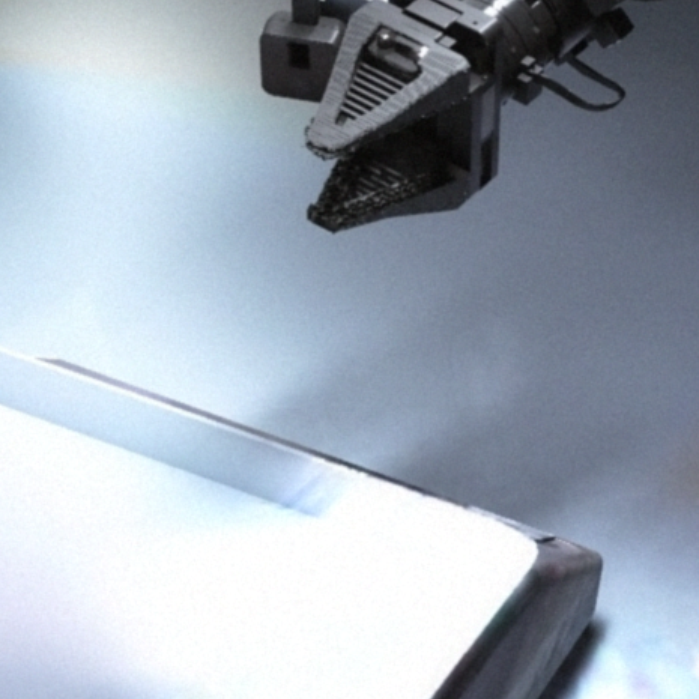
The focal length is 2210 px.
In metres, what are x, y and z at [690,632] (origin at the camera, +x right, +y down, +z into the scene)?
(0.180, 0.149, 1.174)

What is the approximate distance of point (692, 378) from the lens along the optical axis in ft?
4.541

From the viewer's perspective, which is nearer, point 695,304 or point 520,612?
point 520,612

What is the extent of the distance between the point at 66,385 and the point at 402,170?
19.8cm

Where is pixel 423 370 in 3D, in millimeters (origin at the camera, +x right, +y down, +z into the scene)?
(45, 13, 1369)

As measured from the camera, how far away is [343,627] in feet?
3.189

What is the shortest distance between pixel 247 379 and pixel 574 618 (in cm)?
30.3

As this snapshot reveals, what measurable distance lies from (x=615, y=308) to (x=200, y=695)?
60.2 cm

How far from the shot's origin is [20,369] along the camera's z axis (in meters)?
1.109

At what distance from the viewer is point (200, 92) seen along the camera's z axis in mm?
1673

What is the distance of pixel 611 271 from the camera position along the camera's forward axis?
1.489 meters

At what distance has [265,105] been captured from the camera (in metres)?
1.662

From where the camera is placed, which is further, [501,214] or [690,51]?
[690,51]

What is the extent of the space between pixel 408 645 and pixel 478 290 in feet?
1.709

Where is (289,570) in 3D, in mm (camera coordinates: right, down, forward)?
(-27, 100, 1005)

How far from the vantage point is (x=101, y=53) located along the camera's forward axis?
1719 mm

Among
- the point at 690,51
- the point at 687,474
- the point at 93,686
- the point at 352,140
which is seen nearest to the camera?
the point at 93,686

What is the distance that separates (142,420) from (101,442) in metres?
0.023

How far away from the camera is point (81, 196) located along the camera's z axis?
5.001ft

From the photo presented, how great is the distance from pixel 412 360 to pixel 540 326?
0.096 metres

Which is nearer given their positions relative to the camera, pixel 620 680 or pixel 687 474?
pixel 620 680

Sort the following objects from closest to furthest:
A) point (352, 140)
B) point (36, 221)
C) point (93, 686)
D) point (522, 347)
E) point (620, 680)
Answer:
1. point (93, 686)
2. point (352, 140)
3. point (620, 680)
4. point (522, 347)
5. point (36, 221)

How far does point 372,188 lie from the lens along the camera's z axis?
3.532 feet
